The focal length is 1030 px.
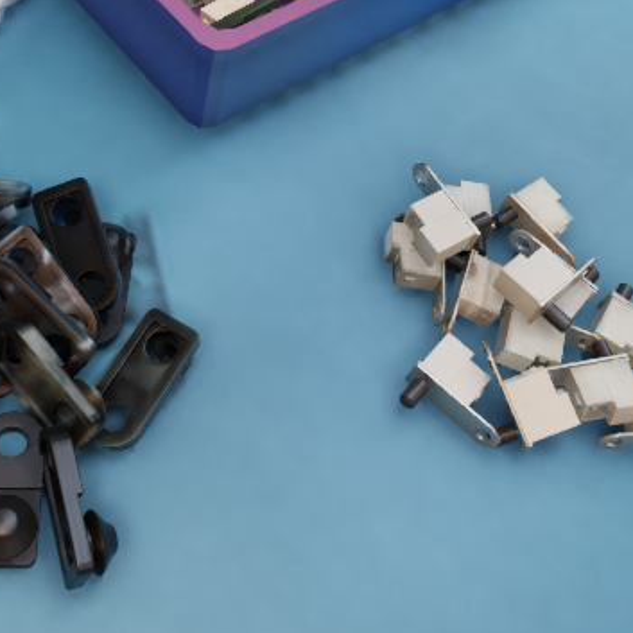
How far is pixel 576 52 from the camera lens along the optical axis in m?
0.468

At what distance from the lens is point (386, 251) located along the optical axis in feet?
1.274

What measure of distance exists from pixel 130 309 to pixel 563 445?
159mm

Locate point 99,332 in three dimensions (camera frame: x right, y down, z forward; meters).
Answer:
(-0.072, 0.005, 0.337)

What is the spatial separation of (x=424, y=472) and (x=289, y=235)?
0.098 m

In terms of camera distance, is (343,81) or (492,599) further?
(343,81)

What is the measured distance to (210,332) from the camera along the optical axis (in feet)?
1.177

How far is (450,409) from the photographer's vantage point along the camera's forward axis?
362 millimetres

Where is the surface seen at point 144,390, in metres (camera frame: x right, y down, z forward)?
(-0.055, 0.023, 0.332)

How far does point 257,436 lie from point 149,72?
15.1 centimetres

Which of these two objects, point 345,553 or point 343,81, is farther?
point 343,81

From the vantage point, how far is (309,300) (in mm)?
374

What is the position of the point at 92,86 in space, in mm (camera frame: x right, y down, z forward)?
(-88, -90, 393)

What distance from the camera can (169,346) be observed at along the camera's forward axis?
13.67 inches

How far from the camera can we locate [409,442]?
35.9 cm

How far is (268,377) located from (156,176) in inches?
3.50

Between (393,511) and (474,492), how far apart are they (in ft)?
0.098

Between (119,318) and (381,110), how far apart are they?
14.9 cm

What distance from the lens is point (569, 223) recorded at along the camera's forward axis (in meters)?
0.410

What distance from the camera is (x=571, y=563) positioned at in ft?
1.162
